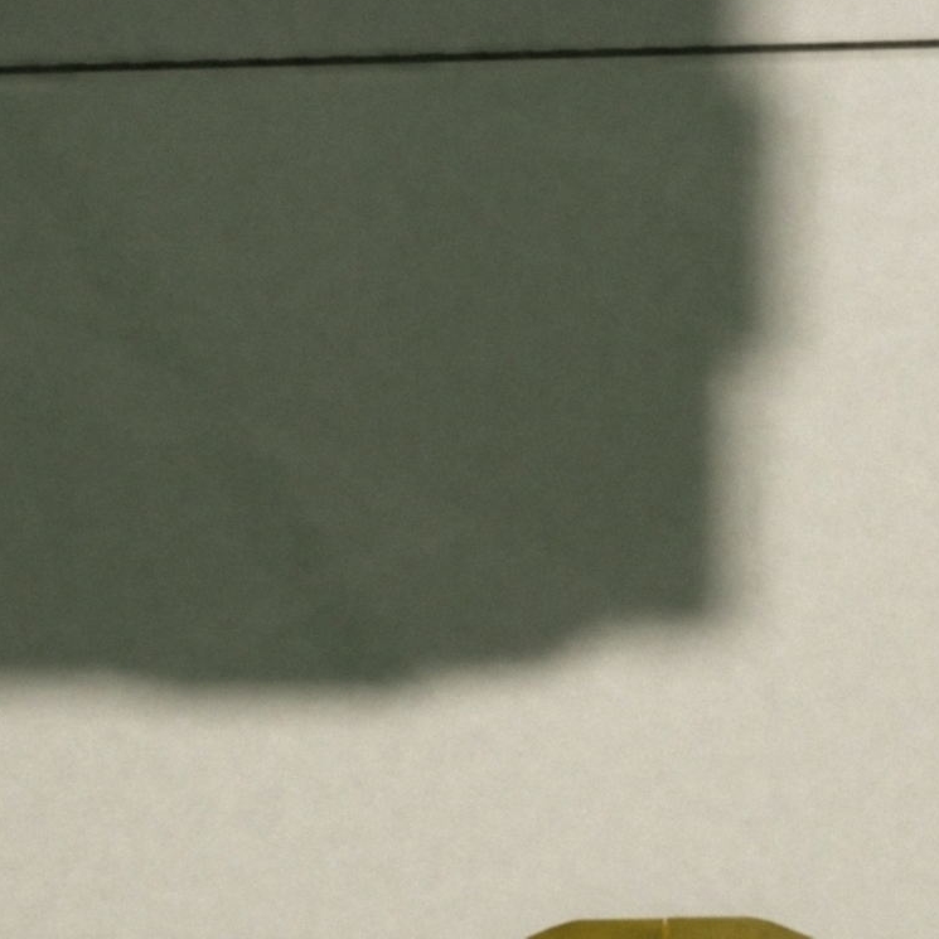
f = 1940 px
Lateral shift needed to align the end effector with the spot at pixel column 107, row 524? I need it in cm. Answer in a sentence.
Taken left-right from the claw, the spot at pixel column 107, row 524 is located 3.9 cm to the left.
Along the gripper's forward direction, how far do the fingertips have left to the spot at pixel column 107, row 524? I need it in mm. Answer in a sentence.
Counting only the direction the gripper points, the spot at pixel column 107, row 524 is ahead of the jaw tips by 46 mm.
